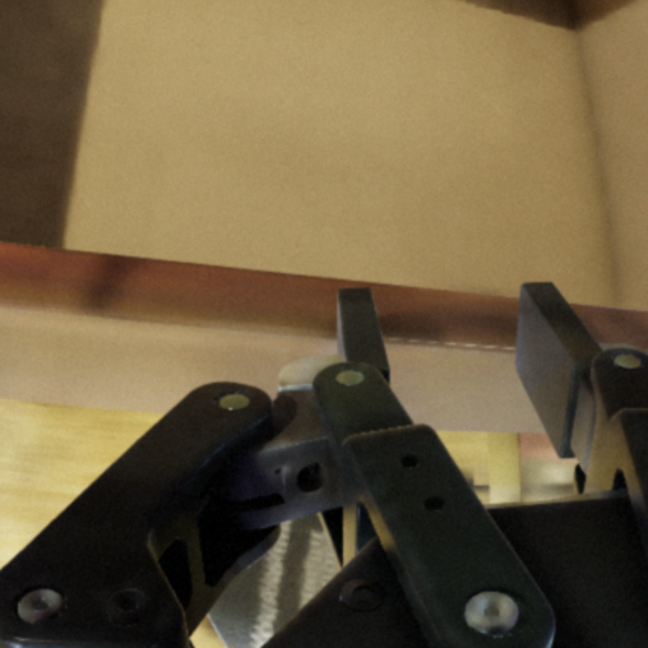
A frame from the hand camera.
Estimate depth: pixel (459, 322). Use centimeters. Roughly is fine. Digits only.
20
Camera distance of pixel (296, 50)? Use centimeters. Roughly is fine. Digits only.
34
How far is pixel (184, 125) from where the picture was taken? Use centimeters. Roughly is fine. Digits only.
31
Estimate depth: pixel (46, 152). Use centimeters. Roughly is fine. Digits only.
29
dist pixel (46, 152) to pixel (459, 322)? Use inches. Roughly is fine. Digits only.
7
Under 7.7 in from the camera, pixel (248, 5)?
No
